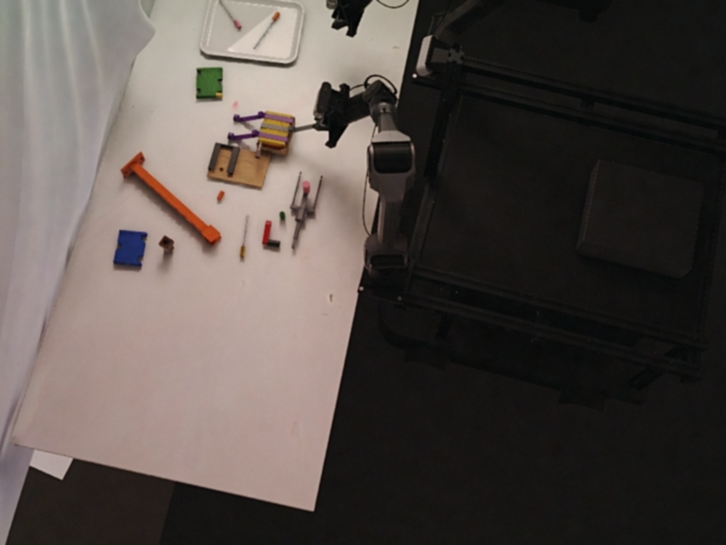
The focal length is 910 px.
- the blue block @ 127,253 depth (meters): 2.20
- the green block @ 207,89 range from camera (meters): 2.36
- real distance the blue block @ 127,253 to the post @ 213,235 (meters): 0.21
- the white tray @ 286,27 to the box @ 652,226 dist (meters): 1.07
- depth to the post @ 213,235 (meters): 2.20
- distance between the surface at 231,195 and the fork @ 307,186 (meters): 0.20
